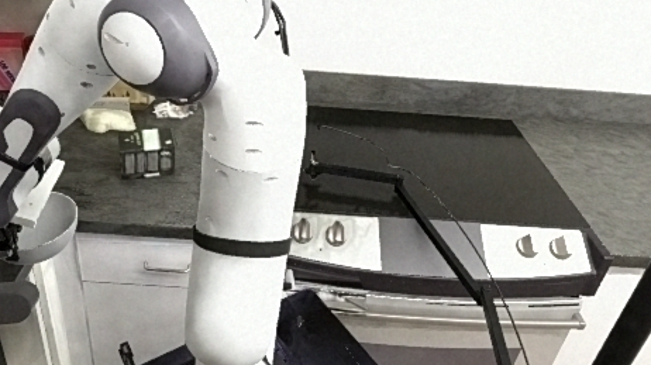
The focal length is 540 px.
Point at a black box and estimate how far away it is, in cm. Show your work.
Location: (154, 144)
Endpoints: (119, 156), (174, 151)
Size in the image = √((174 - 119)² + (156 - 151)²) = 55 px
Actual size ≈ 12.8 cm
Depth = focal length · actual size / size in the image = 540 · 12.8 / 55 = 125.7 cm
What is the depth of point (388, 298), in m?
1.217
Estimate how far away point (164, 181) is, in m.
1.317
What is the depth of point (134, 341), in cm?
141.4
